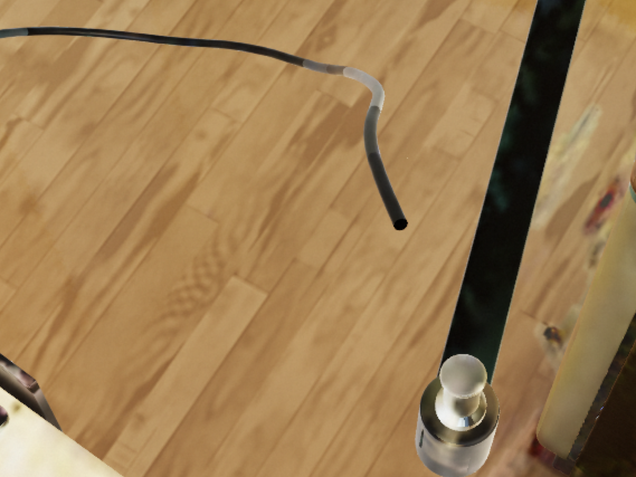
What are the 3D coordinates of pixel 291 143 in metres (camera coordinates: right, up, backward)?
(-0.037, 0.130, -1.914)

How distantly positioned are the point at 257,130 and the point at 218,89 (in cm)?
8.7

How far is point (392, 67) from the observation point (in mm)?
1965

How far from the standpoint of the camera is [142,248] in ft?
6.064

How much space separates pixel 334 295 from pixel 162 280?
0.226 m

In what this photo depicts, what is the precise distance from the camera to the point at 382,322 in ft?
5.876

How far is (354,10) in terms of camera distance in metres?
2.010

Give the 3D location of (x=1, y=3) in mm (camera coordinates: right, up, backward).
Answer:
(-459, 341, -2033)

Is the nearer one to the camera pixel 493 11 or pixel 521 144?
pixel 521 144

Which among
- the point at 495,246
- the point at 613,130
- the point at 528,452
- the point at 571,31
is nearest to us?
the point at 495,246

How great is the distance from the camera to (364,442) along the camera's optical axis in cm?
172.0

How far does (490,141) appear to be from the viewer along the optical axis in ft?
6.255

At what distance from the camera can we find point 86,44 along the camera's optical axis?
1.997 metres

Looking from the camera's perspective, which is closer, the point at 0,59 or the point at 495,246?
the point at 495,246

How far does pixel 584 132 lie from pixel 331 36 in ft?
1.254

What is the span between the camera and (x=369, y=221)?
1.856 metres

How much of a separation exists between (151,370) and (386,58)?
1.831 ft

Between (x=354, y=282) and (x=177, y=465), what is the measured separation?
329mm

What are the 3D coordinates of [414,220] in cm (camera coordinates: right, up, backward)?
(12.8, 2.4, -185.5)

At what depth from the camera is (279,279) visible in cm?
182.2

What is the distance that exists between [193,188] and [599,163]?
0.549m

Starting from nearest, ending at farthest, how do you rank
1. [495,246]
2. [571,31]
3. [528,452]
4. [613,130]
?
[495,246] < [571,31] < [528,452] < [613,130]

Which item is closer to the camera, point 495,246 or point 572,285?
point 495,246
